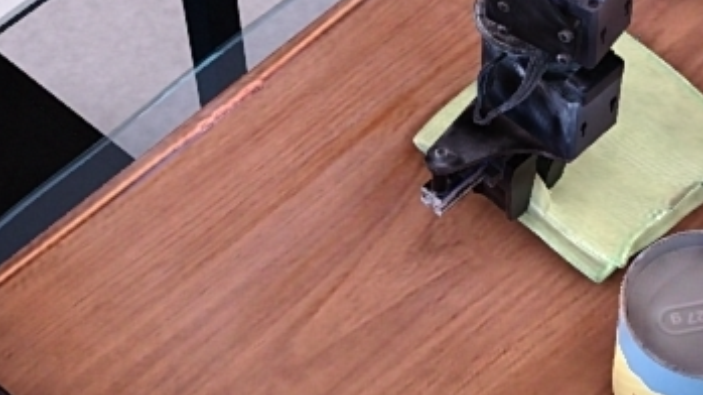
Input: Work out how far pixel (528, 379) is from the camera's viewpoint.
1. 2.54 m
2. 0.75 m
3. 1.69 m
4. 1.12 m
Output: 2
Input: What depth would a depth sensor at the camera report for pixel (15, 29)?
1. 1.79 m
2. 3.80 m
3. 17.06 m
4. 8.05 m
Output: 1
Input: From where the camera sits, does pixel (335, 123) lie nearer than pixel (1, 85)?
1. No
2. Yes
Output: 2
